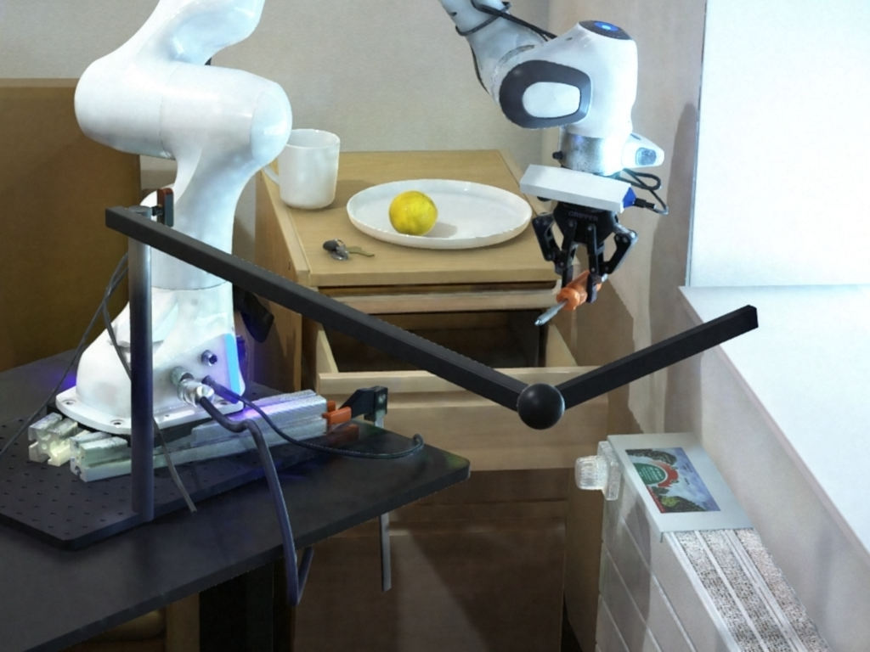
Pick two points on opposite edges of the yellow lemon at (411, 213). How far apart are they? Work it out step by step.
Real size ≈ 6.6 cm
Edges: (395, 230), (429, 196)
Size in pixels = sqrt((429 - 395)^2 + (230 - 196)^2) = 48 px
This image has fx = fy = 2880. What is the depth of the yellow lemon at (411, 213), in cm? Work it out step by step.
Distance = focal length * real size / size in pixels = 2880 * 6.6 / 48 = 396.0 cm
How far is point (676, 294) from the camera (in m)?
3.82
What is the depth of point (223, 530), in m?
3.10
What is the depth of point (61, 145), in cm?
424.8
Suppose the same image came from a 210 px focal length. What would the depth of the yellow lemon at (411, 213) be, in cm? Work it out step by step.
Distance = focal length * real size / size in pixels = 210 * 6.6 / 48 = 28.9 cm
